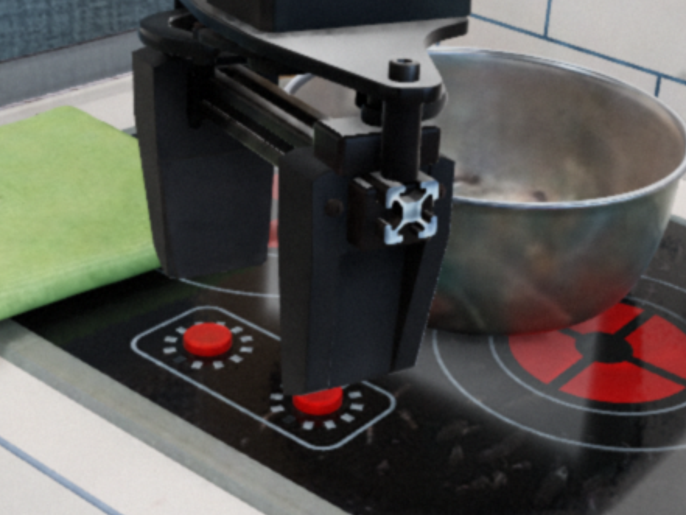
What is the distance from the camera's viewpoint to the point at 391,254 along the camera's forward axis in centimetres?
23.8

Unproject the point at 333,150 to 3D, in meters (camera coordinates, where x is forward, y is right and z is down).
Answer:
(0.218, -0.002, -0.018)

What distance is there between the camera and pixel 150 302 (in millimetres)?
350

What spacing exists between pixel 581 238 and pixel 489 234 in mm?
24

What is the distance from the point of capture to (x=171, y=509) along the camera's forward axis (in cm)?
28.3

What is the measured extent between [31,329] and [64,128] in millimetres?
109

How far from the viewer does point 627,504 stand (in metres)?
0.281

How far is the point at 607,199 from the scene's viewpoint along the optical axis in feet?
1.012

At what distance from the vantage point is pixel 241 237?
29.6 centimetres

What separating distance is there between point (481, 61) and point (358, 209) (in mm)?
198

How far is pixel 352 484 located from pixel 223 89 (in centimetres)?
9.0

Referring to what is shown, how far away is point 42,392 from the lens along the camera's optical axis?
1.048 feet

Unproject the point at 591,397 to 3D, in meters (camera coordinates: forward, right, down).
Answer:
(0.318, 0.062, 0.035)

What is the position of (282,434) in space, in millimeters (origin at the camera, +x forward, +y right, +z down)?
(300, -13, 41)

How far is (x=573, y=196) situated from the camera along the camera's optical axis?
0.402 metres

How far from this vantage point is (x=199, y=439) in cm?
29.7

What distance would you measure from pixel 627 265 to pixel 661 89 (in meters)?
0.136

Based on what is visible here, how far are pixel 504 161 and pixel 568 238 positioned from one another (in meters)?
0.103
